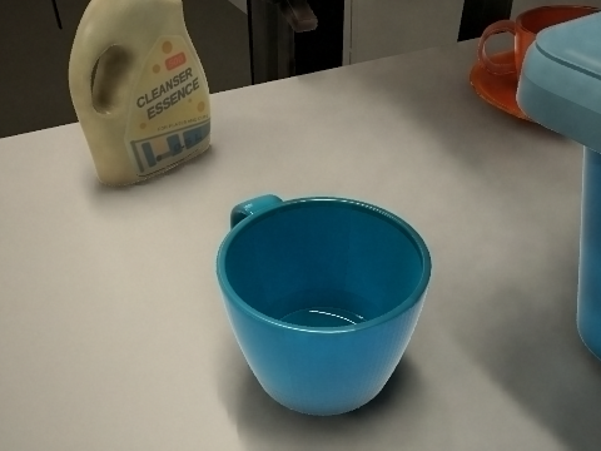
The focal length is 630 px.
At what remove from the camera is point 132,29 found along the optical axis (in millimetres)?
251

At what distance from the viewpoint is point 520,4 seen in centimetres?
118.1

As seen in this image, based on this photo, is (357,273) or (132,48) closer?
(357,273)

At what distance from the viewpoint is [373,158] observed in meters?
0.299

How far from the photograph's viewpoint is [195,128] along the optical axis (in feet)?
0.959

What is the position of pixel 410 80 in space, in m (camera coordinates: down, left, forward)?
(-0.085, -0.064, 0.370)

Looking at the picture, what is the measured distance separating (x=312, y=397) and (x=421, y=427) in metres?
0.034

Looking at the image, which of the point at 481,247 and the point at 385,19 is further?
the point at 385,19

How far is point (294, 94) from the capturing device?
0.356 metres

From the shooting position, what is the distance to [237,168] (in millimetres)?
293

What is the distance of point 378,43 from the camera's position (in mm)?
1666

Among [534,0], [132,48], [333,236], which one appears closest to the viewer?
[333,236]

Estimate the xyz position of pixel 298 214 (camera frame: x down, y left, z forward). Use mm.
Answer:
(-3, 1, 197)

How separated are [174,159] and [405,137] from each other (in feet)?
0.371

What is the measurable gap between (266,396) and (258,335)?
0.127 feet

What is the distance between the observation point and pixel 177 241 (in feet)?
0.821

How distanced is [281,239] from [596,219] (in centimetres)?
9.2
